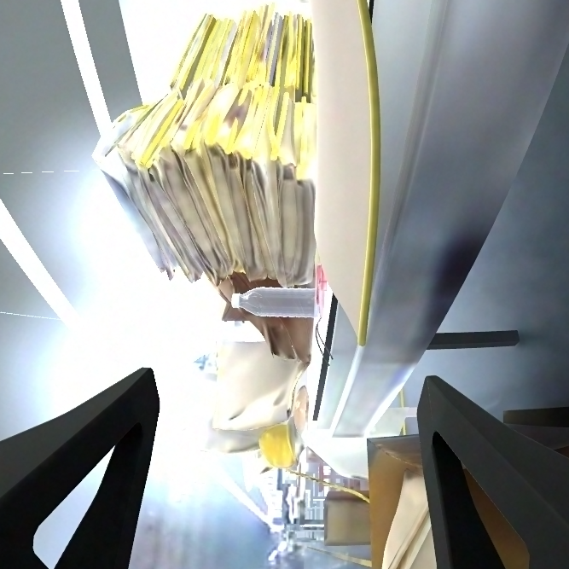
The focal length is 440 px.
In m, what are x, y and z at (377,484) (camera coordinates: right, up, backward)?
(0.272, -0.608, -1.204)

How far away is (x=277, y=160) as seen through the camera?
0.816 m

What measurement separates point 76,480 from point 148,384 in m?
0.039

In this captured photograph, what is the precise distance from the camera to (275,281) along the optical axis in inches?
47.56

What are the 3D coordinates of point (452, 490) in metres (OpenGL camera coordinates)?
(0.038, -0.049, -0.089)

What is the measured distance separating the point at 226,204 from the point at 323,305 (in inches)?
12.59

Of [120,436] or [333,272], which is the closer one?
[120,436]

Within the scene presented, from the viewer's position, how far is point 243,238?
98.7 cm

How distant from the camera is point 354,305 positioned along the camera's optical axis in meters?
0.317

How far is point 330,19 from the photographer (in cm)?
26.1

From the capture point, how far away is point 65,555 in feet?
0.256

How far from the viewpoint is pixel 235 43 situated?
1.041 metres

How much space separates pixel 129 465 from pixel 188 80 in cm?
112.8

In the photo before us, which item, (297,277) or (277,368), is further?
(277,368)

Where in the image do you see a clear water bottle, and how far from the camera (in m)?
[265, 296], 0.896 m

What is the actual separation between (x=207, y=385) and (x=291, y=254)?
908 mm

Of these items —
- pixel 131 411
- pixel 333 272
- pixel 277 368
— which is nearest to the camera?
pixel 131 411

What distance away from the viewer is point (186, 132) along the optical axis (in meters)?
0.843
